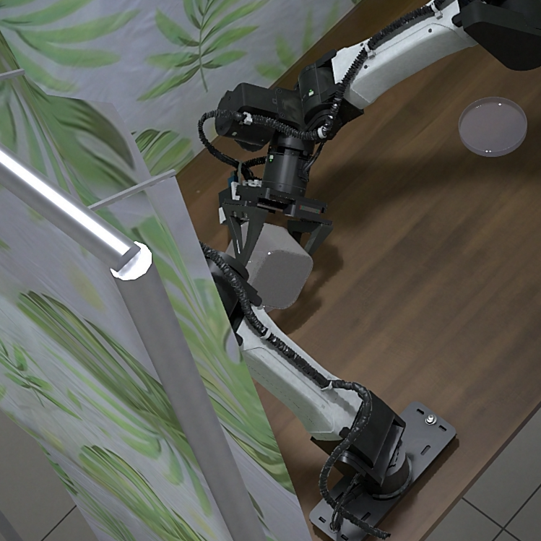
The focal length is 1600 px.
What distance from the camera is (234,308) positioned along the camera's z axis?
1.708 meters

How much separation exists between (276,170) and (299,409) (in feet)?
1.135

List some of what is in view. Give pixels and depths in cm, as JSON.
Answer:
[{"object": "petri dish lid", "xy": [484, 118], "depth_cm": 217.6}]

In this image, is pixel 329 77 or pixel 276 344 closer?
pixel 276 344

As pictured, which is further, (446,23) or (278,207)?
(278,207)

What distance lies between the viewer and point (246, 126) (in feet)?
6.364

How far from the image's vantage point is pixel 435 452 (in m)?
1.905

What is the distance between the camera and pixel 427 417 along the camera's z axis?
6.306 ft

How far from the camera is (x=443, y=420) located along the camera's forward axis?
1925 mm

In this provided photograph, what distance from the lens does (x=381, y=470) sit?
182.4cm

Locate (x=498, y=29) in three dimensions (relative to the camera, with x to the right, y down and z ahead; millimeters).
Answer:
(258, -272, 1802)

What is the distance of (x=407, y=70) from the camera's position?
188.3 cm

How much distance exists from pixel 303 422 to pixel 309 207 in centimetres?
31.6

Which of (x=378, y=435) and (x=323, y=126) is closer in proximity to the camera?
(x=378, y=435)

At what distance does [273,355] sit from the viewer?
5.603 ft

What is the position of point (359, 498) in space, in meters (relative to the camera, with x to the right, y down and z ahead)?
(0.105, 0.269, 1.889)

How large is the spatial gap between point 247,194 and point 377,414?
13.43 inches

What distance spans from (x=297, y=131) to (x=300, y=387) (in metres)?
0.354
